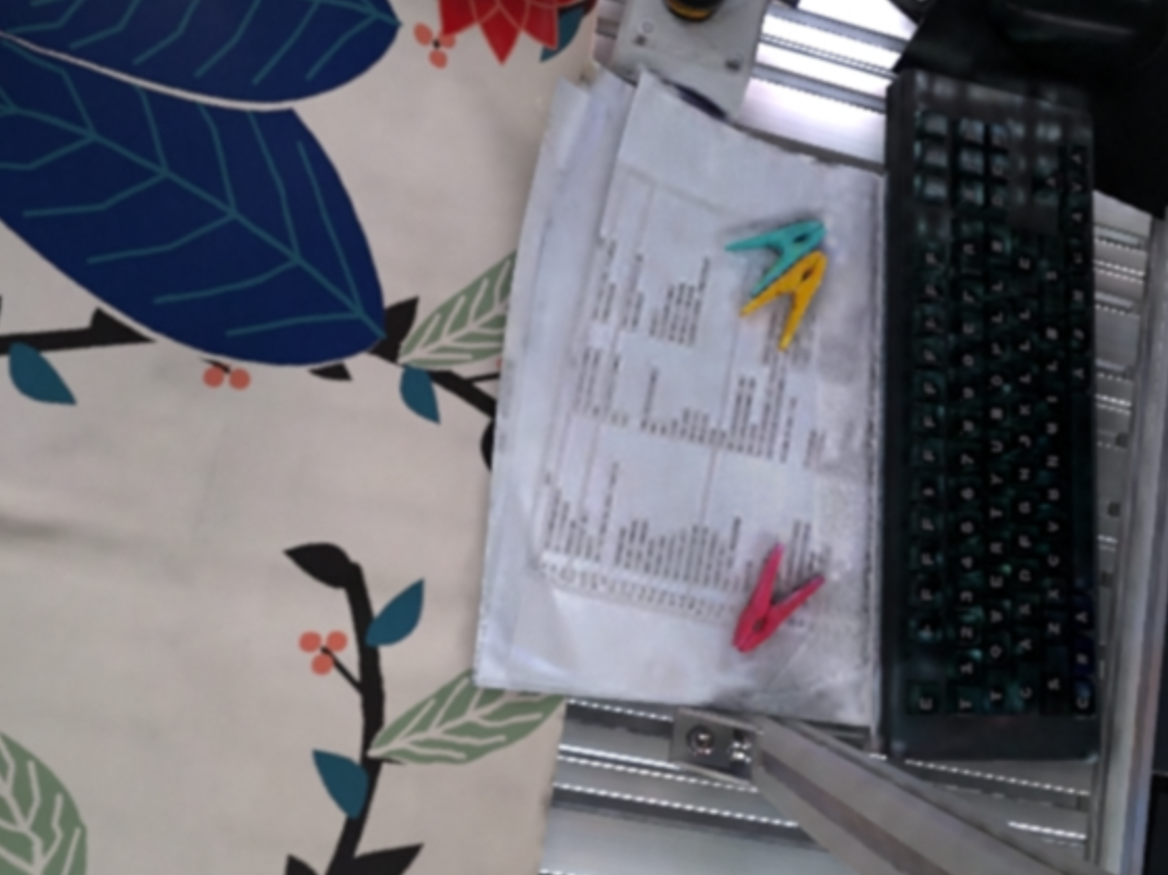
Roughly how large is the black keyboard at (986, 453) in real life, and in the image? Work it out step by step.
Physical span ≈ 36.5 cm
Endpoints: (986, 87), (986, 760)
Span in the image = 760 - 87 = 673 px
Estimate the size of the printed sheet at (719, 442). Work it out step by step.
Physical span ≈ 29.1 cm
Endpoints: (688, 698), (758, 139)
Span in the image = sqrt((758 - 688)^2 + (698 - 139)^2) = 563 px
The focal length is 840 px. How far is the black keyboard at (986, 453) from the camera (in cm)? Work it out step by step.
Distance = focal length * physical span / span in the image = 840 * 36.5 / 673 = 45.6 cm
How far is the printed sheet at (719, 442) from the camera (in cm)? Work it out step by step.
Distance = focal length * physical span / span in the image = 840 * 29.1 / 563 = 43.4 cm
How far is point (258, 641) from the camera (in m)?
0.387
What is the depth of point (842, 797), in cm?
29.3
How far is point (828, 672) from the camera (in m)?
0.423
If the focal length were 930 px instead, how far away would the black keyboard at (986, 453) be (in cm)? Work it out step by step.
Distance = focal length * physical span / span in the image = 930 * 36.5 / 673 = 50.4 cm
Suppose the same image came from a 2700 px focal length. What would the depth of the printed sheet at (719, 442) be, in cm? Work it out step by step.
Distance = focal length * physical span / span in the image = 2700 * 29.1 / 563 = 139.6 cm
